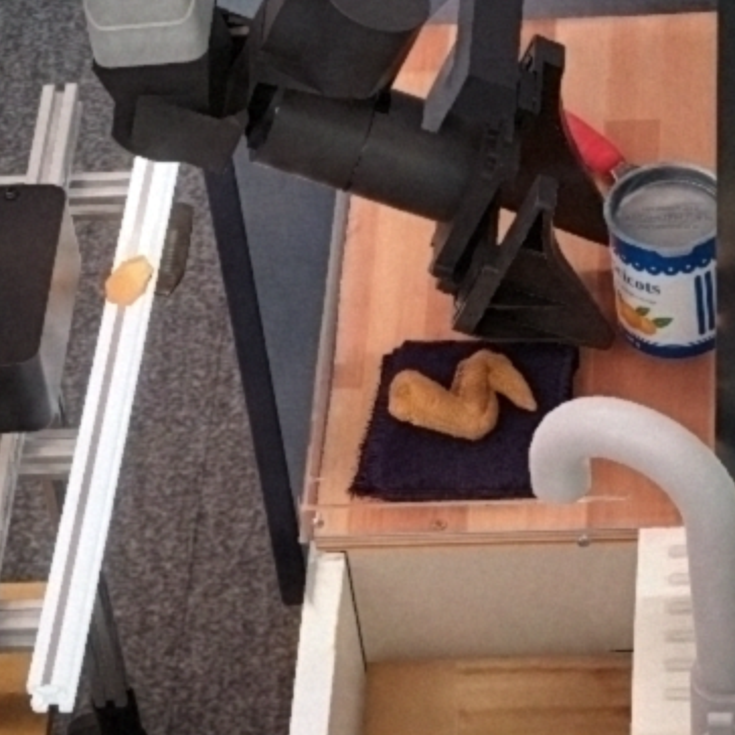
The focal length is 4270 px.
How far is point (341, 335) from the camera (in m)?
2.216
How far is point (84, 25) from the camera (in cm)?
325.0
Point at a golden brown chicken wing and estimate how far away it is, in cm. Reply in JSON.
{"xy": [407, 387], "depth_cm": 212.8}
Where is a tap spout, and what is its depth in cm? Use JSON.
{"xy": [713, 531], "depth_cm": 184.2}
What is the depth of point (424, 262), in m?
2.248
